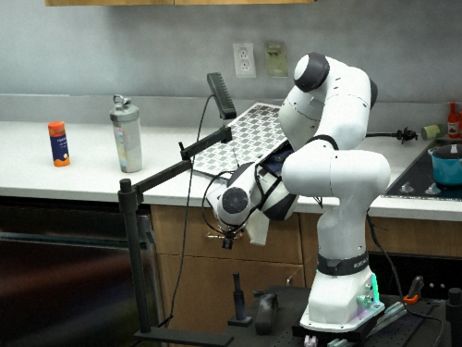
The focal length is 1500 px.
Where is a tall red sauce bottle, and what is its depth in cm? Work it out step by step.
Pixel: (452, 120)
Edges: (453, 102), (453, 138)
Apparent span = 138 − 102 = 36 px
Physical span ≈ 11.1 cm
Distance from the camera = focal length × physical span / apparent span = 1500 × 11.1 / 36 = 462.5 cm
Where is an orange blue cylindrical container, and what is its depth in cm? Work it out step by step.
Pixel: (55, 136)
Edges: (55, 121), (62, 166)
Apparent span = √((62 − 55)² + (166 − 121)²) = 46 px
Physical span ≈ 14.2 cm
Distance from the camera = focal length × physical span / apparent span = 1500 × 14.2 / 46 = 463.0 cm
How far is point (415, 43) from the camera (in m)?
4.480
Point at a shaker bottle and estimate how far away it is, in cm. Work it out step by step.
Pixel: (129, 128)
Edges: (122, 96), (133, 173)
Apparent span = √((133 − 122)² + (173 − 96)²) = 78 px
Physical span ≈ 24.0 cm
Distance from the camera = focal length × physical span / apparent span = 1500 × 24.0 / 78 = 461.5 cm
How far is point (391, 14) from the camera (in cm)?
448.4
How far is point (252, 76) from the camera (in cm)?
476.0
